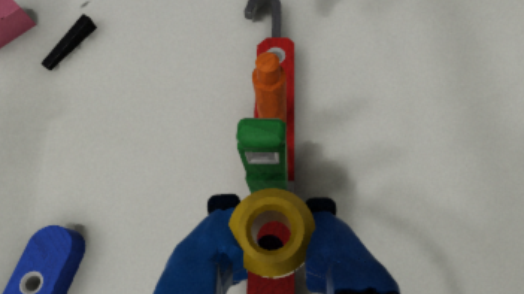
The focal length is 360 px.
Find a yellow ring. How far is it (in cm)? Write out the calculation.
Position in the image: (275, 205)
Edges: (259, 191), (290, 274)
Apparent size = √((290 - 259)² + (274 - 191)²) = 89 px
Physical size ≈ 2.6 cm
Distance = focal length · physical size / apparent size = 360 · 2.6 / 89 = 10.5 cm
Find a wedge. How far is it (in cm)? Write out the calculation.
Position in the image: (64, 48)
Edges: (43, 66), (91, 19)
Apparent size = √((91 - 43)² + (66 - 19)²) = 67 px
Physical size ≈ 4.4 cm
Distance = focal length · physical size / apparent size = 360 · 4.4 / 67 = 23.6 cm
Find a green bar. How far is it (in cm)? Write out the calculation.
Position in the image: (256, 157)
Edges: (240, 156), (286, 154)
Apparent size = √((286 - 240)² + (156 - 154)²) = 46 px
Physical size ≈ 1.6 cm
Distance = focal length · physical size / apparent size = 360 · 1.6 / 46 = 12.5 cm
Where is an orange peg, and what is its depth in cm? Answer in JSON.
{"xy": [275, 90], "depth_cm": 15.6}
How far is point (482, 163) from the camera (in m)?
0.218
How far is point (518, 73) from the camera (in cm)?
24.0
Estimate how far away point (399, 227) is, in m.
0.205
